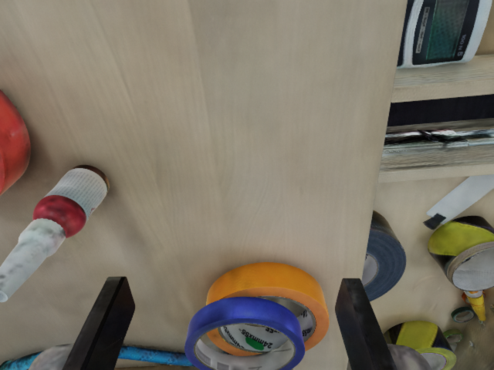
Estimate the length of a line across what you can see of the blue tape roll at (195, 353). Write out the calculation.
Physical size ≈ 8.8 cm
Edge pixels: (186, 333), (301, 333)
Apparent size = 301 − 186 = 115 px
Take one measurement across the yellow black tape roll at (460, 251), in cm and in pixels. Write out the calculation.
Physical size ≈ 9.7 cm
Edge pixels: (460, 217), (460, 289)
Apparent size = 289 − 217 = 72 px
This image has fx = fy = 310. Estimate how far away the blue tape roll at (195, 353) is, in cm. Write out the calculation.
Distance from the camera = focal length × physical size / apparent size = 310 × 8.8 / 115 = 23.7 cm
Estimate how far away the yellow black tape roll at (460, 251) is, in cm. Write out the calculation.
Distance from the camera = focal length × physical size / apparent size = 310 × 9.7 / 72 = 41.8 cm
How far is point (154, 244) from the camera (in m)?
0.240
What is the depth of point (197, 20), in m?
0.156
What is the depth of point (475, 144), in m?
0.314
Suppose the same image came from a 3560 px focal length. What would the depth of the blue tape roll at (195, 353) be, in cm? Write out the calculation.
Distance from the camera = focal length × physical size / apparent size = 3560 × 8.8 / 115 = 272.4 cm
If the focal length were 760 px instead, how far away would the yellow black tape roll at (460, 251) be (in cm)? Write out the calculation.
Distance from the camera = focal length × physical size / apparent size = 760 × 9.7 / 72 = 102.4 cm
